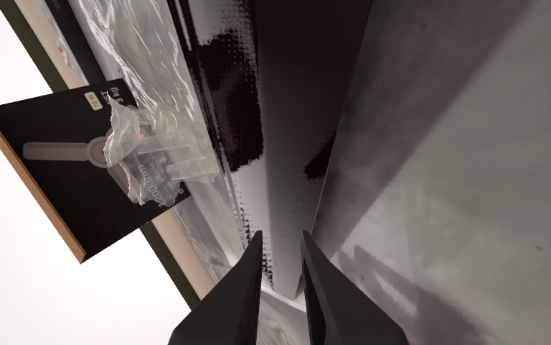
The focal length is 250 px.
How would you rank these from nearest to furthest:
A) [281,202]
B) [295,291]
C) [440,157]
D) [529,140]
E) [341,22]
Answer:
[341,22] → [529,140] → [440,157] → [281,202] → [295,291]

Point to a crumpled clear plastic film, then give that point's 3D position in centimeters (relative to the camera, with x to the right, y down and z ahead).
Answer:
[148, 153], at (-13.9, -2.1, 27.2)

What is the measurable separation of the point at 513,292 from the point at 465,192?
2.22 inches

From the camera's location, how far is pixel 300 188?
0.137 meters

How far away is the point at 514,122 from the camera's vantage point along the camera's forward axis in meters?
0.090

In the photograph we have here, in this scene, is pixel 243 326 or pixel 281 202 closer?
pixel 243 326

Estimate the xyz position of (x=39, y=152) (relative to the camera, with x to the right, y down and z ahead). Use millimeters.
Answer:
(-365, -32, 385)

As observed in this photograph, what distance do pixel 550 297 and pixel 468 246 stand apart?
0.034m

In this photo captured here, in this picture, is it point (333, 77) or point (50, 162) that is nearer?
point (333, 77)

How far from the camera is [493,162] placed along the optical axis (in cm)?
10.0

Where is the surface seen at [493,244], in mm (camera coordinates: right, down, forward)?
(101, 33, 115)

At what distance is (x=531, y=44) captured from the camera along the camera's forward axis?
0.078m

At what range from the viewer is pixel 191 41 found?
0.135 metres

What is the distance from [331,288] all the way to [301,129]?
6.3 cm

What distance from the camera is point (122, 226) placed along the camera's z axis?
0.434 metres

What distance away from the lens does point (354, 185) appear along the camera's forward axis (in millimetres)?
163

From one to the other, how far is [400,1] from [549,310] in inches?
5.88

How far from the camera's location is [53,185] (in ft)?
1.270
